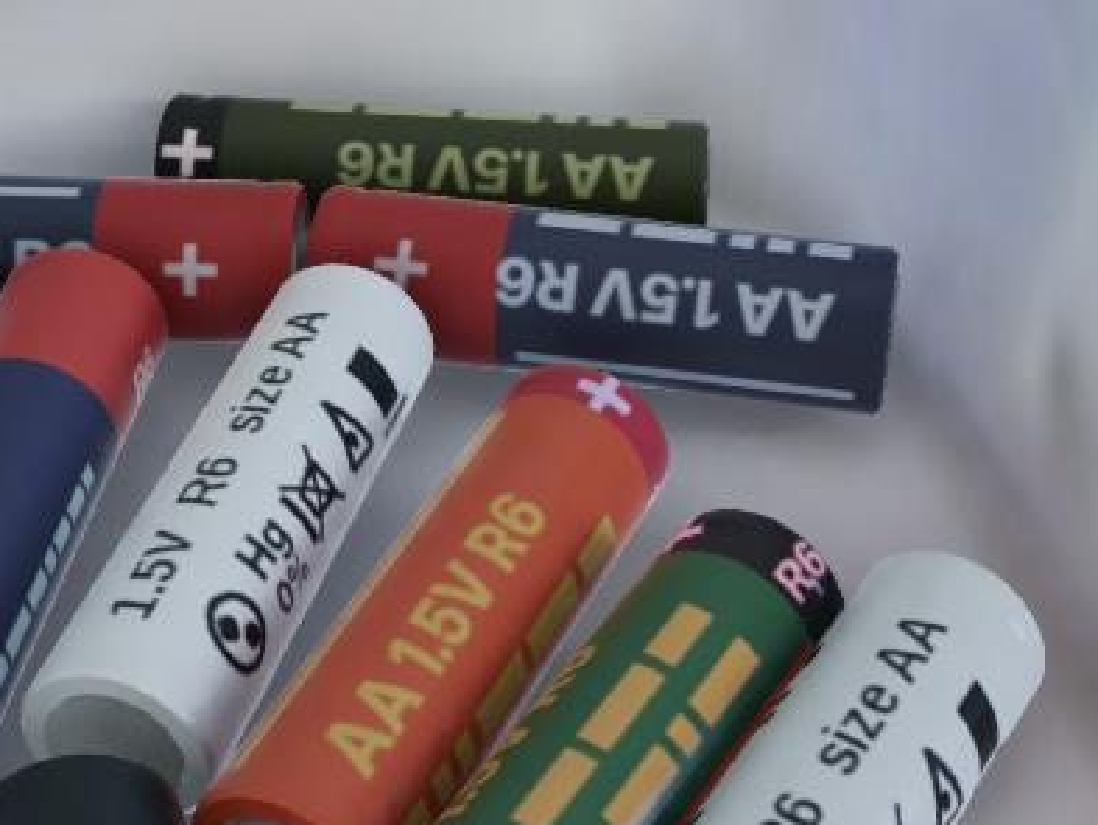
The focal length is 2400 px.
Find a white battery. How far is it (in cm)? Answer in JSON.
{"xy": [286, 412], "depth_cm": 17.8}
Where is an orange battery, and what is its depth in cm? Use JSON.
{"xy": [319, 776], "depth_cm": 14.9}
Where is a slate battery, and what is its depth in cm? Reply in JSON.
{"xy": [498, 255], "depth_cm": 19.7}
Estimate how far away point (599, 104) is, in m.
0.229
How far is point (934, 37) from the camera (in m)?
0.202
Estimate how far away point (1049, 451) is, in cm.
18.6
